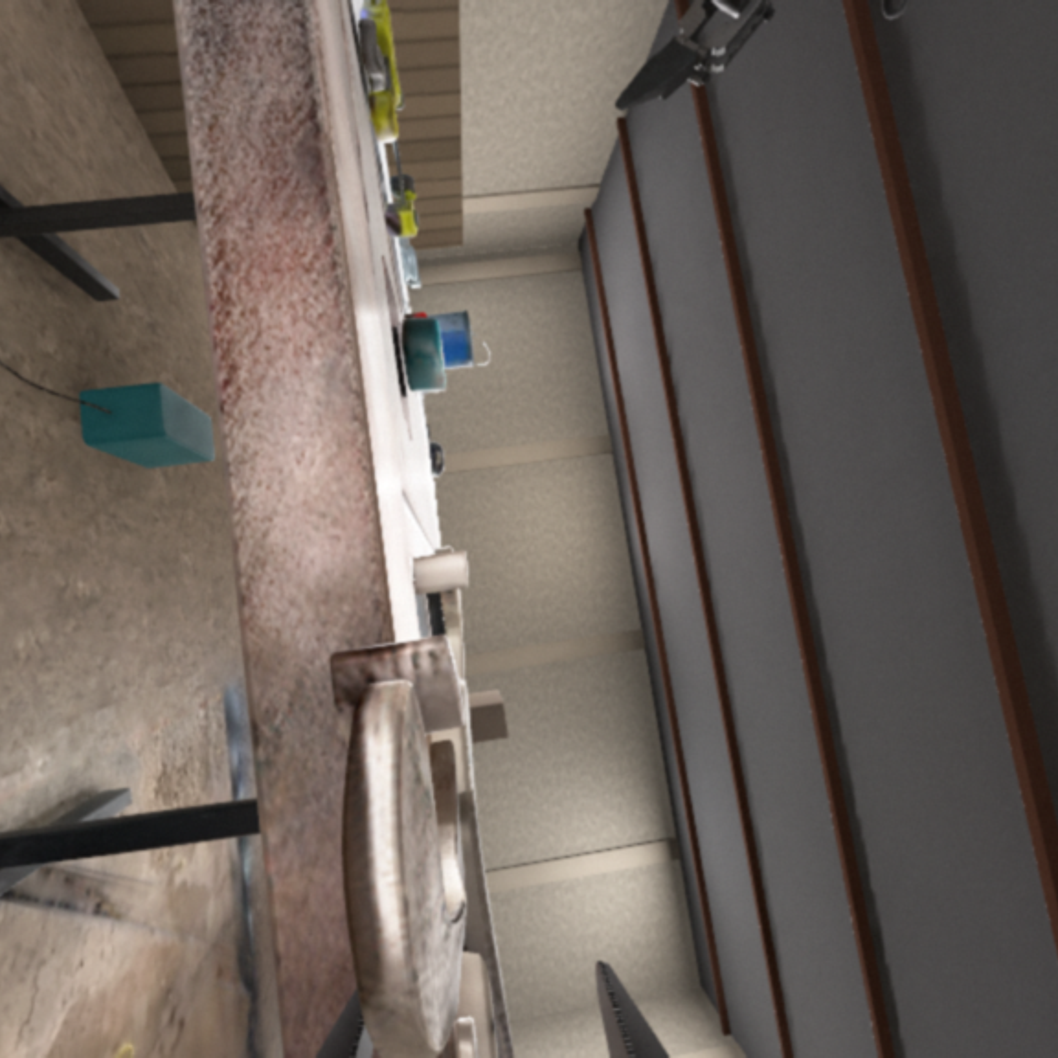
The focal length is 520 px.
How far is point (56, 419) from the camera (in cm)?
139.7
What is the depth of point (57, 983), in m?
1.16
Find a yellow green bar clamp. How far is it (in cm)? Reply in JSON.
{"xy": [390, 101], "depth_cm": 47.4}
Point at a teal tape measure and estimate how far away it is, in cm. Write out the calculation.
Pixel: (423, 342)
Edges: (418, 312), (426, 390)
Size in pixels = √((426 − 418)² + (390 − 312)²) = 78 px
Real size ≈ 6.7 cm
Distance from the camera = focal length × real size / size in pixels = 520 × 6.7 / 78 = 44.7 cm
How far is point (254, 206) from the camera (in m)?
0.18
